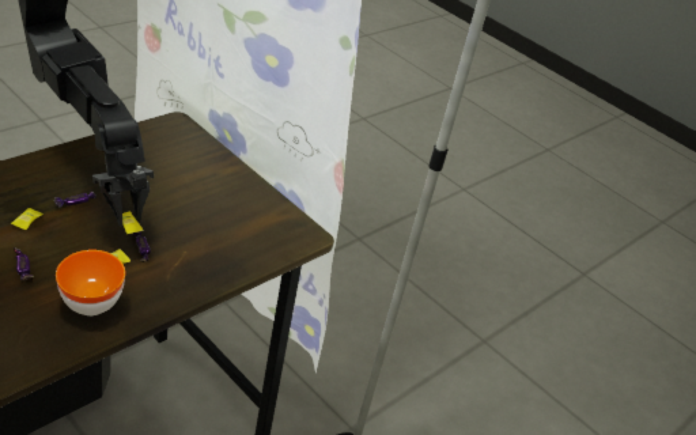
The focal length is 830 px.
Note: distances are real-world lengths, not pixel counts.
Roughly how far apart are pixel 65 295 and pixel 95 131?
0.316m

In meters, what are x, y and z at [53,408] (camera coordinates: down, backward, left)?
(0.487, -2.105, 0.750)

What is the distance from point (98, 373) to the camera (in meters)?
2.152

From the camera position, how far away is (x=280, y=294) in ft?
6.113

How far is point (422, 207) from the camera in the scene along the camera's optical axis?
1.705 meters

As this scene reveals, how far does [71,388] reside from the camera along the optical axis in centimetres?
210.9

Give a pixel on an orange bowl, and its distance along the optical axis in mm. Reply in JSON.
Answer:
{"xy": [101, 269], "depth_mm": 1516}

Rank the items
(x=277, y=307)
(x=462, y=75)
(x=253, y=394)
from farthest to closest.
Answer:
(x=253, y=394)
(x=277, y=307)
(x=462, y=75)

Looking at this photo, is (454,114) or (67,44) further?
(67,44)

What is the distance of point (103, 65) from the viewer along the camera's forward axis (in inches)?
66.04

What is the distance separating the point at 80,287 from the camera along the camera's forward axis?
1.494 m

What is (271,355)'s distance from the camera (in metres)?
1.984

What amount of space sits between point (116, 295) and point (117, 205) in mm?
189

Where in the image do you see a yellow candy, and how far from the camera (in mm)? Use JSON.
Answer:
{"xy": [27, 215], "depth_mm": 1656}

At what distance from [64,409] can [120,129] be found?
3.126 feet

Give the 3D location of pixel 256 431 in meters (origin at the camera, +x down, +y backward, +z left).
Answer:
(0.563, -2.170, 0.241)

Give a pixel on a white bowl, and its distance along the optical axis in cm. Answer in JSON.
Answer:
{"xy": [87, 310], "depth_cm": 144.5}

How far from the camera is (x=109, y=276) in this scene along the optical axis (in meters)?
1.511

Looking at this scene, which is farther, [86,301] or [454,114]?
[454,114]

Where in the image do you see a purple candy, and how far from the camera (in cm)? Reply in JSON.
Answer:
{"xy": [25, 263], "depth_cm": 155.2}

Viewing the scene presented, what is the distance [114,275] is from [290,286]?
44.2cm
